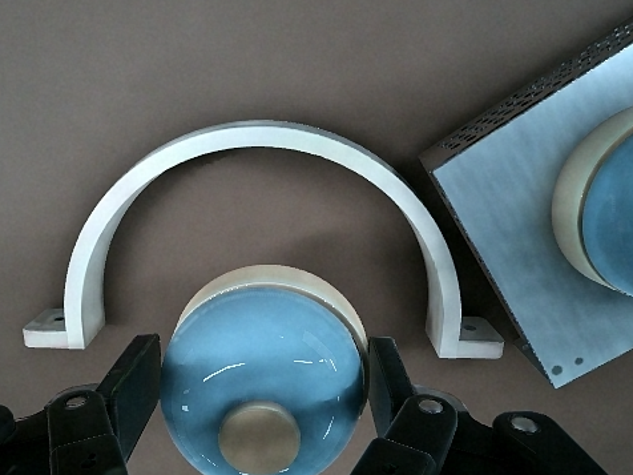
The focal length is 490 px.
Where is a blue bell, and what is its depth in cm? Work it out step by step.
Pixel: (307, 382)
Opposite edges: (171, 339), (359, 417)
Size in the image = √((359 − 171)² + (417 − 339)²) = 204 px
Physical size ≈ 5.6 cm
Depth = focal length × physical size ÷ size in the image = 490 × 5.6 ÷ 204 = 13.5 cm
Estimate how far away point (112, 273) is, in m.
0.219
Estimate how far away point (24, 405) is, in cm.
23.9
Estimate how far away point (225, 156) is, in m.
0.204
